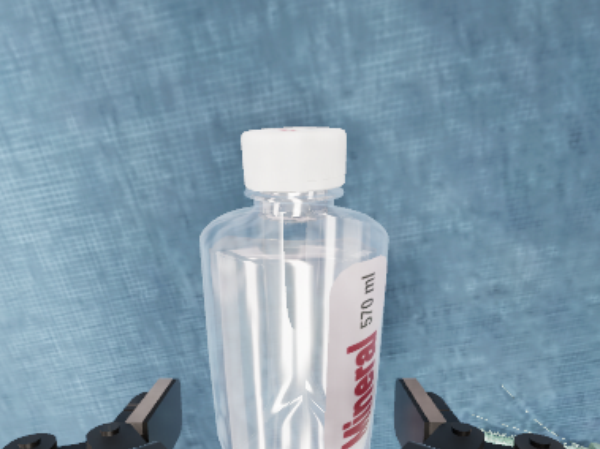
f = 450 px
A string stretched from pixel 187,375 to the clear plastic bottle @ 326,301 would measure 106 mm.
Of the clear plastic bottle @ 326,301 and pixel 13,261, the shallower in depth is the clear plastic bottle @ 326,301.
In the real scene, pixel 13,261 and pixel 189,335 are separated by 78 mm, point to point.
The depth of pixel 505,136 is 176 mm.
